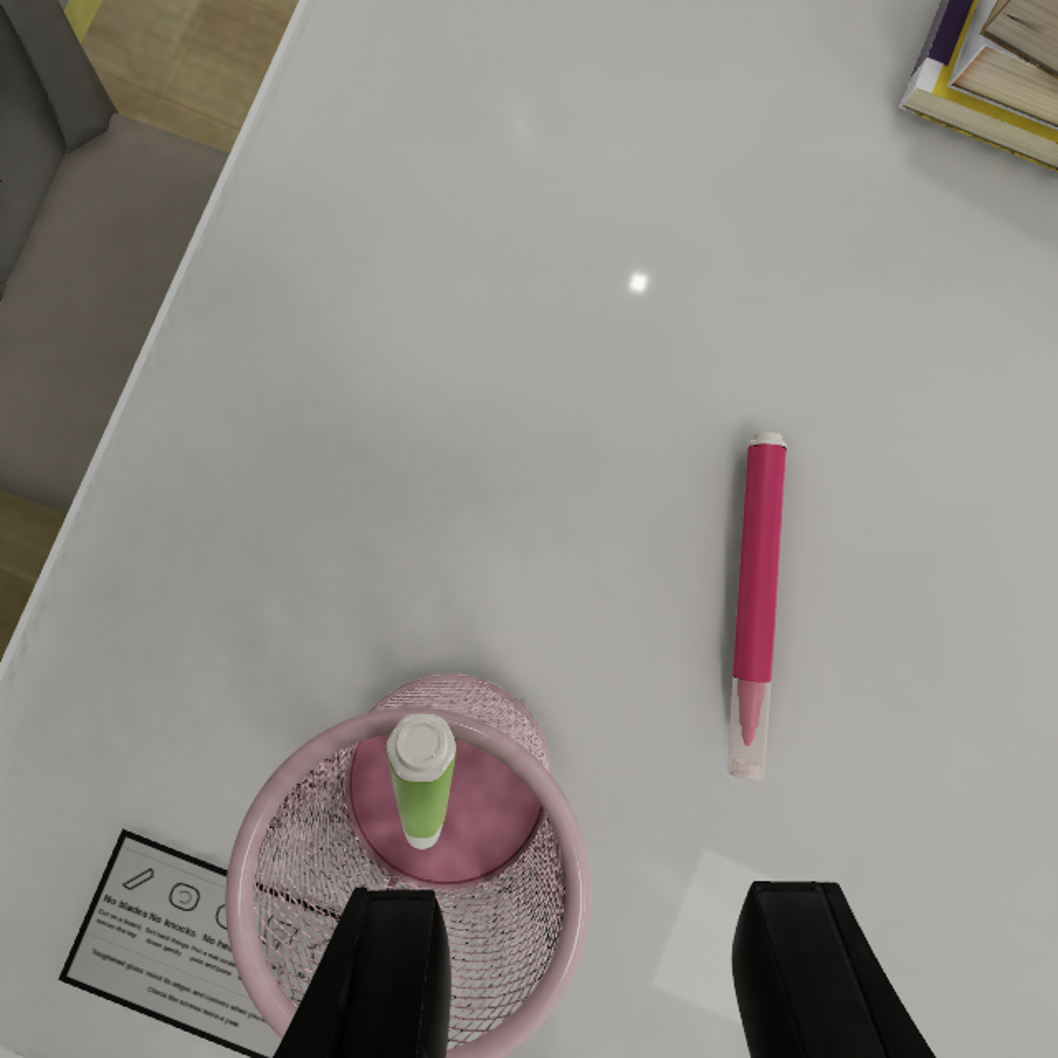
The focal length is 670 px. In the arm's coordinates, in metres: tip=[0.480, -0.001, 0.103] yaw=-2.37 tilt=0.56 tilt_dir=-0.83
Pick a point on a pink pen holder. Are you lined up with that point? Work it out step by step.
Pink pen holder: pixel (500, 824)
Where the gripper would land: (563, 798)
Gap right in the image ≈ -0.017 m
Gap up in the image ≈ -0.038 m
Image right, in the arm's axes = (cos(yaw), sin(yaw)) = (cos(-2.37), sin(-2.37)) = (-0.717, -0.697)
Image up, in the arm's axes = (-sin(yaw), cos(yaw)) = (0.697, -0.717)
Move = gap right * image right + gap up * image up = -0.017 * (-0.717, -0.697) + (-0.038) * (0.697, -0.717) = (-0.014, 0.039) m
Target = tip + move = (0.480, -0.001) + (-0.014, 0.039) = (0.466, 0.038) m
Distance to move = sqrt((-0.014)^2 + 0.039^2) = 0.041 m
Lined up (within 0.02 m)? 0.041 >= 0.02, so no
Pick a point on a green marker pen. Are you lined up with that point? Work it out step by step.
Green marker pen: pixel (415, 772)
Where the gripper would land: (563, 798)
Gap right in the image ≈ -0.032 m
Gap up in the image ≈ 0.013 m
Image right, in the arm's axes = (cos(yaw), sin(yaw)) = (cos(-2.37), sin(-2.37)) = (-0.717, -0.697)
Image up, in the arm's axes = (-sin(yaw), cos(yaw)) = (0.697, -0.717)
Move = gap right * image right + gap up * image up = -0.032 * (-0.717, -0.697) + 0.013 * (0.697, -0.717) = (0.032, 0.013) m
Target = tip + move = (0.480, -0.001) + (0.032, 0.013) = (0.512, 0.012) m
Distance to move = sqrt(0.032^2 + 0.013^2) = 0.035 m
Lined up (within 0.02 m)? 0.035 >= 0.02, so no
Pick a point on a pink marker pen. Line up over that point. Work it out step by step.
Pink marker pen: pixel (762, 452)
Where the gripper would land: (563, 798)
Gap right in the image ≈ 0.082 m
Gap up in the image ≈ 0.102 m
Image right, in the arm's axes = (cos(yaw), sin(yaw)) = (cos(-2.37), sin(-2.37)) = (-0.717, -0.697)
Image up, in the arm's axes = (-sin(yaw), cos(yaw)) = (0.697, -0.717)
Move = gap right * image right + gap up * image up = 0.082 * (-0.717, -0.697) + 0.102 * (0.697, -0.717) = (0.012, -0.130) m
Target = tip + move = (0.480, -0.001) + (0.012, -0.130) = (0.492, -0.131) m
Distance to move = sqrt(0.012^2 + (-0.130)^2) = 0.131 m
Lined up before moving (within 0.02 m)? 0.131 >= 0.02, so no
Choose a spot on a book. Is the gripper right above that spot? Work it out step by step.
Book: pixel (1032, 136)
Where the gripper would land: (563, 798)
Gap right in the image ≈ 0.197 m
Gap up in the image ≈ 0.231 m
Image right, in the arm's axes = (cos(yaw), sin(yaw)) = (cos(-2.37), sin(-2.37)) = (-0.717, -0.697)
Image up, in the arm's axes = (-sin(yaw), cos(yaw)) = (0.697, -0.717)
Move = gap right * image right + gap up * image up = 0.197 * (-0.717, -0.697) + 0.231 * (0.697, -0.717) = (0.020, -0.303) m
Target = tip + move = (0.480, -0.001) + (0.020, -0.303) = (0.500, -0.304) m
Distance to move = sqrt(0.020^2 + (-0.303)^2) = 0.304 m
Lined up (within 0.02 m)? 0.304 >= 0.02, so no
